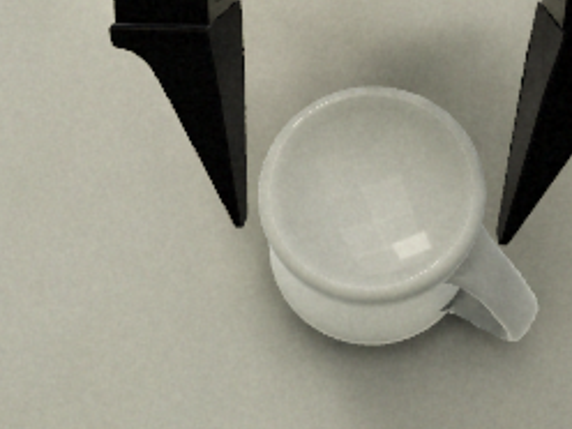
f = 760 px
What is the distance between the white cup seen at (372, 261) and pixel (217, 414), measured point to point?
The Euclidean distance from the white cup seen at (372, 261) to pixel (217, 414) measures 12.7 centimetres.
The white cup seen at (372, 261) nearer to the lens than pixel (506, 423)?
yep
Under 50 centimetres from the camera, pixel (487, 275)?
yep
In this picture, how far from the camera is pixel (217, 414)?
The estimated depth of pixel (217, 414) from the camera is 31.7 centimetres.
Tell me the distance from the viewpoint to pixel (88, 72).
The range from the camera to pixel (88, 72) is 35.6 centimetres.
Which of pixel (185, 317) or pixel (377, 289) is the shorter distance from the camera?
Of pixel (185, 317) and pixel (377, 289), the shallower in depth is pixel (377, 289).
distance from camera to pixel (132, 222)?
The camera sees pixel (132, 222) at a depth of 33.8 centimetres.
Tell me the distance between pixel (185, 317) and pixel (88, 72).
The 3D distance between pixel (185, 317) and pixel (88, 72) comes to 12.6 centimetres.
